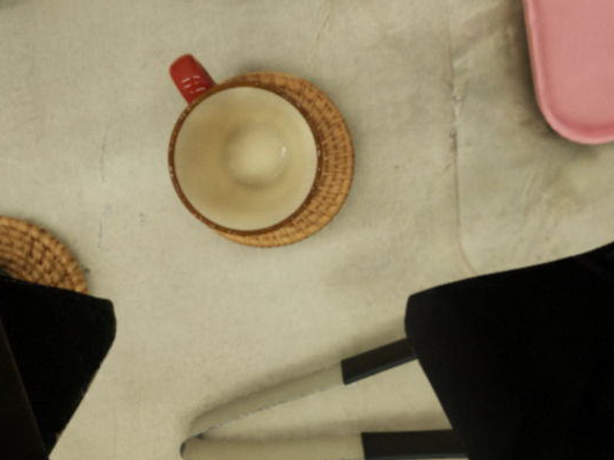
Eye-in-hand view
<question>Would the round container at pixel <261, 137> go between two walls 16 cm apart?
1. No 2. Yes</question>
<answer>2</answer>
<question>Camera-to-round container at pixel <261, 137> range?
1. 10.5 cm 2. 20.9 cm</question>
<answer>2</answer>
